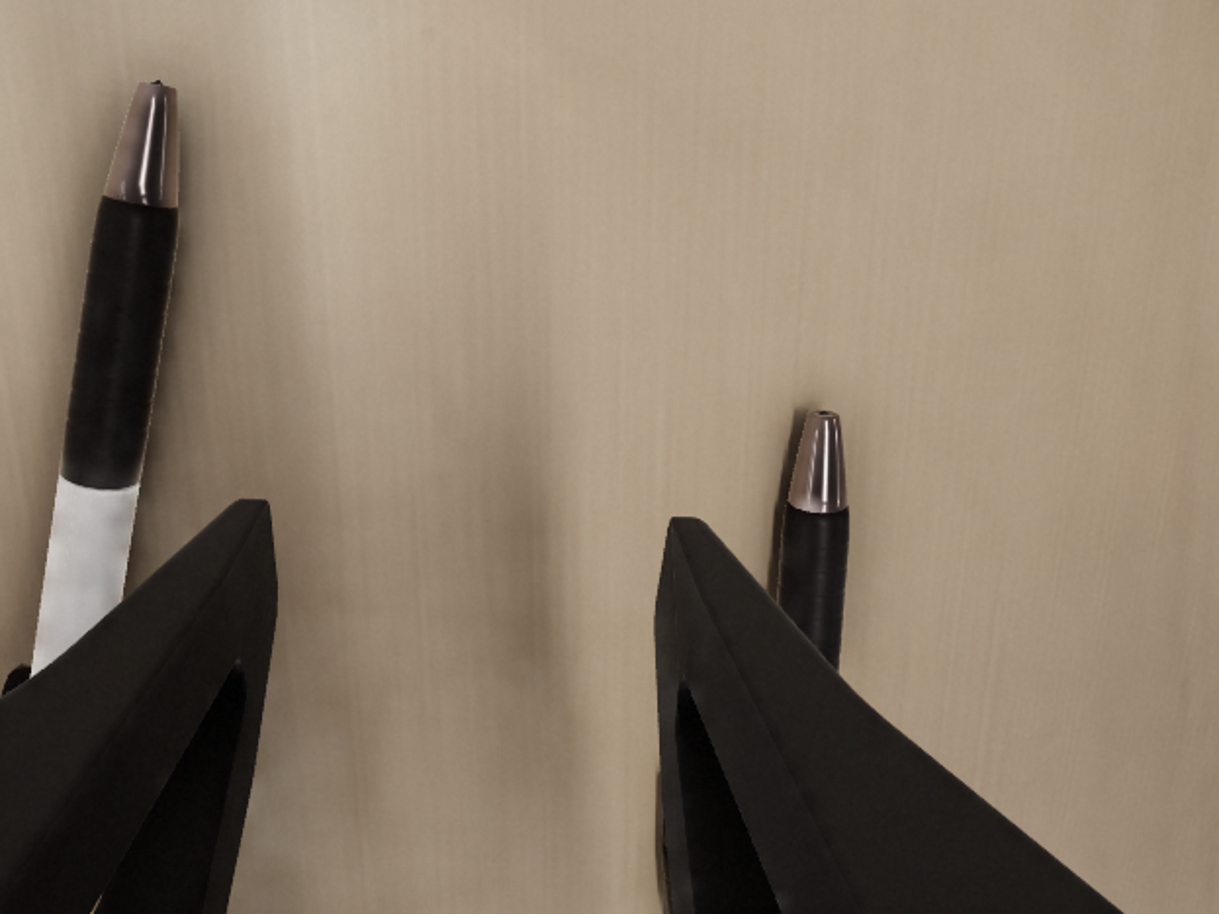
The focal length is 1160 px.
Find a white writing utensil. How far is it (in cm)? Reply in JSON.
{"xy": [128, 239], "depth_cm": 14.9}
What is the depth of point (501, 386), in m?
0.18
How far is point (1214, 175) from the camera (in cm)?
20.2
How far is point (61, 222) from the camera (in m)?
0.16
